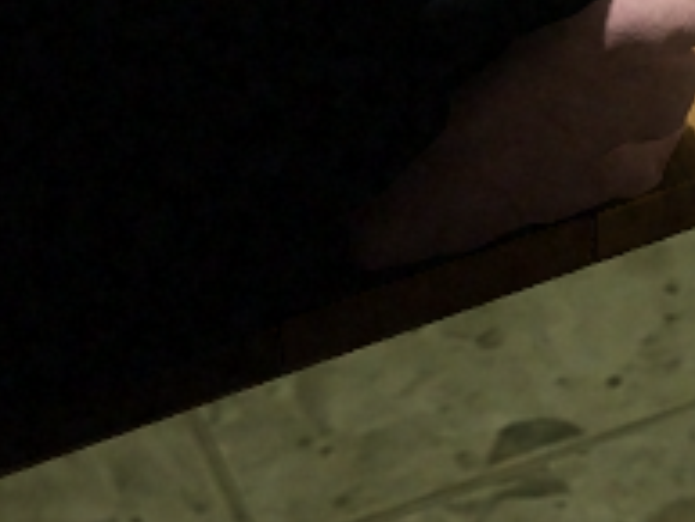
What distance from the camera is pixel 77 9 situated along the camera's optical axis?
39.30 inches

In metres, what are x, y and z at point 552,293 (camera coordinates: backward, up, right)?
(-2.151, -0.019, 0.121)

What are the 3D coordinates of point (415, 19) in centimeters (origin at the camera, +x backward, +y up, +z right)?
(-106.0, 7.0, 2.0)

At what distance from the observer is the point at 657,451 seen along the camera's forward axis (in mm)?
2074

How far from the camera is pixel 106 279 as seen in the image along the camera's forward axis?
1102mm

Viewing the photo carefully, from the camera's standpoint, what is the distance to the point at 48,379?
3.695 ft

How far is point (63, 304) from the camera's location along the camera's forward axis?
109.9 cm

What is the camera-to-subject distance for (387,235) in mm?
1141

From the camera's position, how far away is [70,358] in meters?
1.12

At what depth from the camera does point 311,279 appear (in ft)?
3.74

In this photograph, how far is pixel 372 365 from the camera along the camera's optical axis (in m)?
2.12
